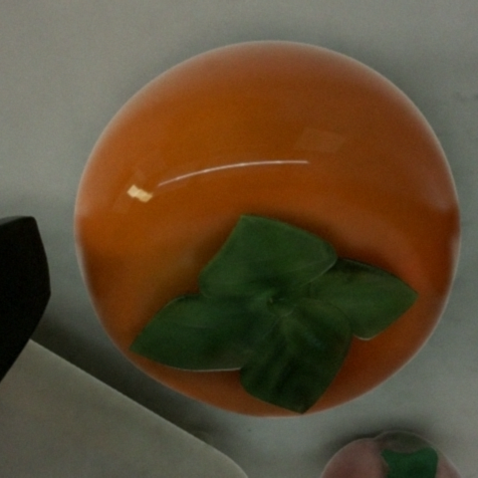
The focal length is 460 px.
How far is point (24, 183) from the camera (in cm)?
13.6
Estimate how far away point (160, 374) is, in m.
0.097
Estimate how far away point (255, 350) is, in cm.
9.4
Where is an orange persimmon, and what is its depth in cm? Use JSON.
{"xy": [258, 218], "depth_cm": 6.8}
